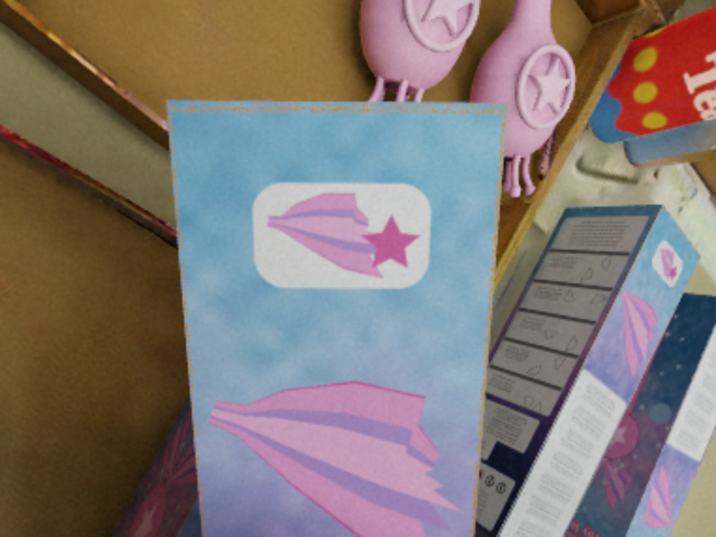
Is the separation between the toy wand box @ <301, 408> and the camera under 200 millimeters? Yes.
Say how far the red bottle @ <694, 51> is from the toy wand box @ <301, 408>. 471 millimeters.
Between the pink plastic wand @ <397, 36> and the spot at <707, 38>, what's the distance? 266 millimeters.
What's the range from the camera to the red bottle @ <694, 51>? 446 millimeters.
So how far away from us is the spot at <12, 340> in this picture? 304 millimeters.
What is the distance between the camera and the pink plastic wand @ <397, 36>? 363 millimeters.
Can you tell me whether the spot at <388, 171> or the spot at <93, 414> is closer to the camera? The spot at <388, 171>.
